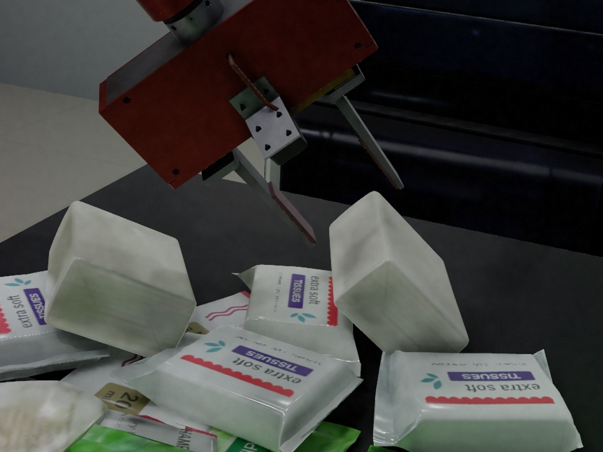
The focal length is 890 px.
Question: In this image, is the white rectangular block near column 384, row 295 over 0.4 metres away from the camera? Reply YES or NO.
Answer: YES

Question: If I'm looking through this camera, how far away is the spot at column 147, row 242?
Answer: approx. 0.642 metres

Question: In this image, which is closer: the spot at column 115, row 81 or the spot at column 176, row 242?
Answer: the spot at column 115, row 81

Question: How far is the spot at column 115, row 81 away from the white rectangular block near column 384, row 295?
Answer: approx. 0.219 metres

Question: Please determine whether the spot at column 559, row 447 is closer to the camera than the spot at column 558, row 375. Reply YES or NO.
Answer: YES

